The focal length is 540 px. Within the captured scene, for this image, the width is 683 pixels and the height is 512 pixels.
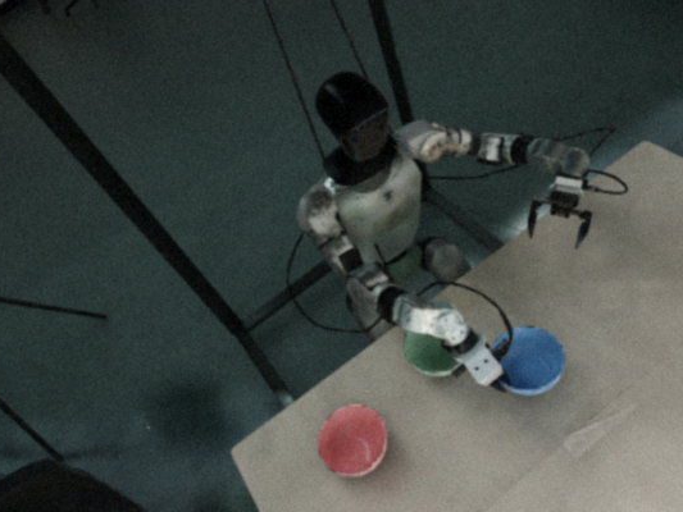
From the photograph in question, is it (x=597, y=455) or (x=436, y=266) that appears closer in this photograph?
(x=597, y=455)

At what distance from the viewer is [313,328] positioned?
2.232m

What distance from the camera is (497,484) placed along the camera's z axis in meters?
0.932

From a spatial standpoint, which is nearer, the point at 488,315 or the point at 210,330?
the point at 488,315

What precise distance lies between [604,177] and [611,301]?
0.352 metres

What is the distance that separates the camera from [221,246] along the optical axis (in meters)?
2.722

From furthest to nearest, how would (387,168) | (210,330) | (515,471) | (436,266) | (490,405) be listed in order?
1. (210,330)
2. (436,266)
3. (387,168)
4. (490,405)
5. (515,471)

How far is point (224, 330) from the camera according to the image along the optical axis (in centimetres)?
237.0

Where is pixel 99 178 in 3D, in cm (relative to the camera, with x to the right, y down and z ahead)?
(-68.3, -21.9, 155.3)

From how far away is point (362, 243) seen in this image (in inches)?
46.54

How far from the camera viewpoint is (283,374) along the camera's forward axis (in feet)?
7.012

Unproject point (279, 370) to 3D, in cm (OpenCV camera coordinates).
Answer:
(-24.3, 45.2, 215.4)

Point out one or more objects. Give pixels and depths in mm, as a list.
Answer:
- black rod (9, 414): 2084 mm
- pink bowl (359, 432): 1062 mm

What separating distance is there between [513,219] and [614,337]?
1289mm

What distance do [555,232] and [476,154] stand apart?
25.3 cm

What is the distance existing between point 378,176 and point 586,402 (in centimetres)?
57.7

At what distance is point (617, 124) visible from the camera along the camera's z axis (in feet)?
7.932

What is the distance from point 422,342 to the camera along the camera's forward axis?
1134 millimetres
